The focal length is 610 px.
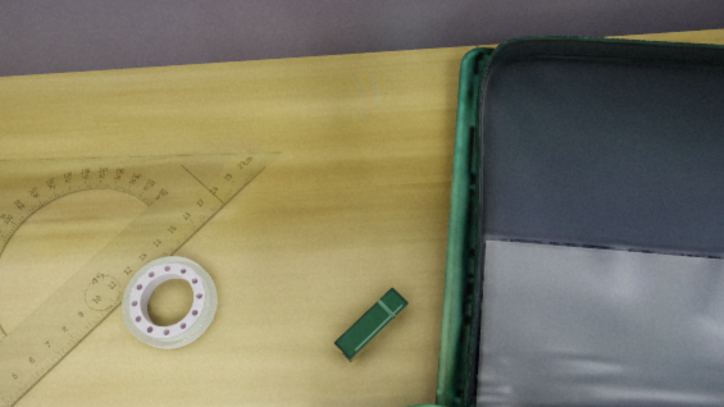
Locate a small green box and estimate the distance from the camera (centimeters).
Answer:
(383, 307), 29.2 centimeters

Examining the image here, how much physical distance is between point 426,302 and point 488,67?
118 mm

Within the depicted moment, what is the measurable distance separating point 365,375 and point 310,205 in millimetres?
93

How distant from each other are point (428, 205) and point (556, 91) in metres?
0.085

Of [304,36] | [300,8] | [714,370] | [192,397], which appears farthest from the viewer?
[304,36]

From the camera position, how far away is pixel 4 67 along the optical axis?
0.364 meters

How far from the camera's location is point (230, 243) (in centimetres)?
32.0

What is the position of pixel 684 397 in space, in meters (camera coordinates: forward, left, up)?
(0.261, -0.138, -0.083)

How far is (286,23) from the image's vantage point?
331 millimetres

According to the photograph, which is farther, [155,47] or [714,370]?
[155,47]

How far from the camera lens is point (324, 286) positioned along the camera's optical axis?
1.009ft

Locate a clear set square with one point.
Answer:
(177, 187)

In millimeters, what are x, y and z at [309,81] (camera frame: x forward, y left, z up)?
(358, 31, 71)

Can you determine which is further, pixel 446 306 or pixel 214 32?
pixel 214 32

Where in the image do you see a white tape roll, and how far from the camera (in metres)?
[200,316], 0.295 metres

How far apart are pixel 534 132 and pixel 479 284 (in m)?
0.077

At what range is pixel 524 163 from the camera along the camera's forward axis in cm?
28.9

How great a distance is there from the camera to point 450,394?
0.274 m

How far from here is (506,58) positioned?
297 mm

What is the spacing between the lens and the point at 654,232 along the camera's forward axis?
277mm
